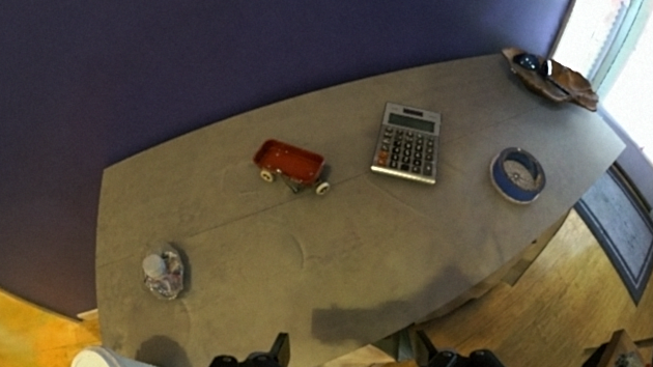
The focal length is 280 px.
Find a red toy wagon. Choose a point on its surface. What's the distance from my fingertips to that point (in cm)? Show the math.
Where the fingertips would meet: at (351, 338), depth ≈ 17.6 cm
Red toy wagon: at (295, 162), depth ≈ 40.1 cm
Ahead = object depth − fingertip depth = 40.1 − 17.6 = 22.5 cm
Right of the fingertips ≈ -7.3 cm
Down from the fingertips ≈ -13.4 cm
Distance = √(ahead² + right² + down²) = √(22.5² + (-7.3)² + (-13.4)²) = 27.2 cm
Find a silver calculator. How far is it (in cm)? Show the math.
Location: (413, 144)
Edges: (378, 136), (439, 150)
Size in pixels = √((439 − 378)² + (150 − 136)²) = 63 px
True size ≈ 10.2 cm
Distance from the camera = focal length × true size / size in pixels = 280 × 10.2 / 63 = 45.3 cm
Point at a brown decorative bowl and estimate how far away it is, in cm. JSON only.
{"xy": [540, 83], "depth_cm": 57.4}
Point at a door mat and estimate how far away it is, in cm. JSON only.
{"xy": [598, 205], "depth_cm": 118.9}
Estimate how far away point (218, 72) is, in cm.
43.3
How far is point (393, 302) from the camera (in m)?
0.307
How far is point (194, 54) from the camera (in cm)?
38.6
